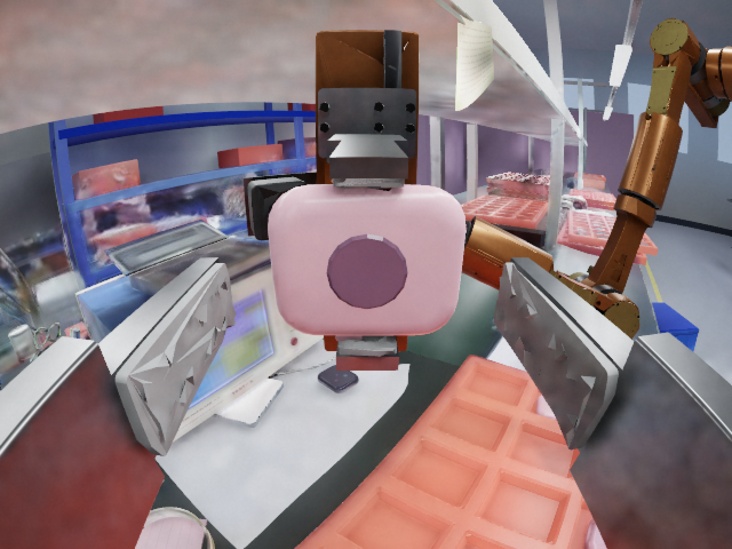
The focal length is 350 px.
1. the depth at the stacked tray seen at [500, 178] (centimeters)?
167.1 centimeters from the camera.
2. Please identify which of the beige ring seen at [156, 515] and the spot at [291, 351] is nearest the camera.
The beige ring seen at [156, 515] is closest.
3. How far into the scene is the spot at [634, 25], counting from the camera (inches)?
Around 32.4 inches.
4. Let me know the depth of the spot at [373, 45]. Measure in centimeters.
Depth: 12.5 centimeters.
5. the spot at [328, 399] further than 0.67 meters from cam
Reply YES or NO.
NO.
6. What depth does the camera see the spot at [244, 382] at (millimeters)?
370 millimeters from the camera.
